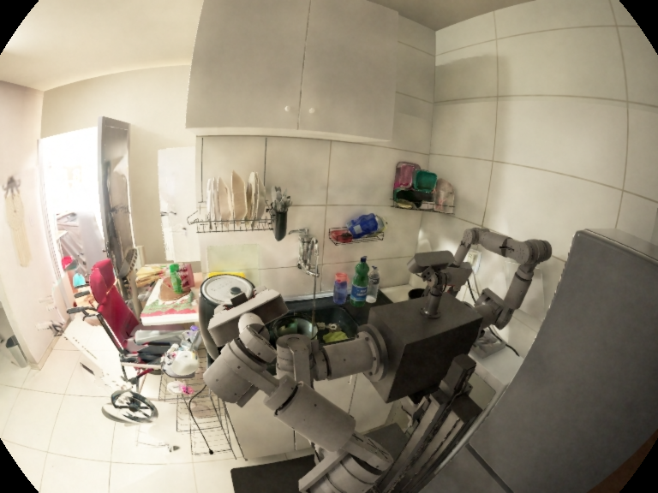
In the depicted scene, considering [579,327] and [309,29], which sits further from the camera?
[309,29]

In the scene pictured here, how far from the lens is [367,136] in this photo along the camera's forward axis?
0.93 metres

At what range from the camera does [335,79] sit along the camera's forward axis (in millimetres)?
807

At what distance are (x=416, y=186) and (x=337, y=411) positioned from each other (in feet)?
4.22

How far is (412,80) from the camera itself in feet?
4.12

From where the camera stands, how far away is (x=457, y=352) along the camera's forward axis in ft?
2.31

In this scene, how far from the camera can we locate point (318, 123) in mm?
848

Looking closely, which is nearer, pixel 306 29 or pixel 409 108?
pixel 306 29

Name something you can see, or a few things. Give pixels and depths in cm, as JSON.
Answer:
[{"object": "glass cutting board", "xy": [247, 263], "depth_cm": 126.6}, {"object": "blue plastic pack", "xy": [360, 224], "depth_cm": 133.6}, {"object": "green bottle", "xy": [361, 290], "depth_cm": 141.8}]

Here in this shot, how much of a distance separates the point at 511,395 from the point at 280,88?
40.96 inches

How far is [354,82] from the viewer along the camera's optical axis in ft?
2.74

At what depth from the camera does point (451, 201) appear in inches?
51.26

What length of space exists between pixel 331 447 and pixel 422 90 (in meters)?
1.67

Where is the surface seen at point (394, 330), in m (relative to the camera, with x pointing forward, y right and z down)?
(0.636, 0.168, 0.217)

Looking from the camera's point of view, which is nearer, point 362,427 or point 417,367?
point 417,367

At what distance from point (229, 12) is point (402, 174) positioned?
117.5cm

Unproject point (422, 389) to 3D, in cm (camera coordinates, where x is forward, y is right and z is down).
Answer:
(71.0, 29.7, 45.1)

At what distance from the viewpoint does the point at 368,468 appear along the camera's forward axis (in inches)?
12.32
